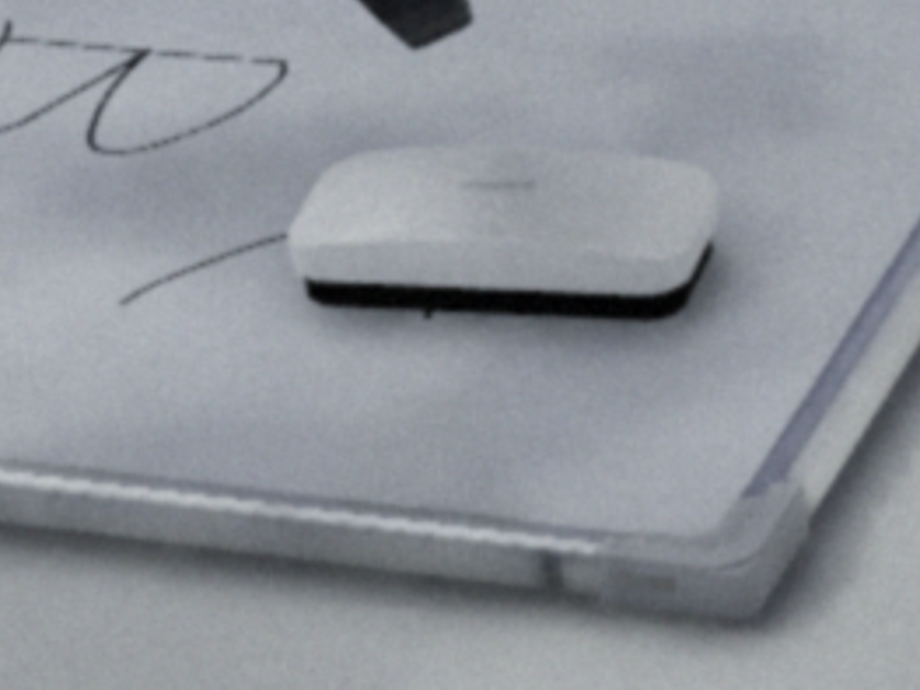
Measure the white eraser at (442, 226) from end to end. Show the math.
True size ≈ 13.1 cm
Edge pixels: (294, 220), (709, 239)
Size in the image = sqrt((709 - 294)^2 + (239 - 220)^2) = 415 px
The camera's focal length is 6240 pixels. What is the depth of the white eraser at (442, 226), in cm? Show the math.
Distance = focal length * true size / size in the image = 6240 * 13.1 / 415 = 197.0 cm
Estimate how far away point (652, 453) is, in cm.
184.5
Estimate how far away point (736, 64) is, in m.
2.050
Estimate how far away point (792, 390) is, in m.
1.865
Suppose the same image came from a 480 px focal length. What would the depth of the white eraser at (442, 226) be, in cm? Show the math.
Distance = focal length * true size / size in the image = 480 * 13.1 / 415 = 15.2 cm
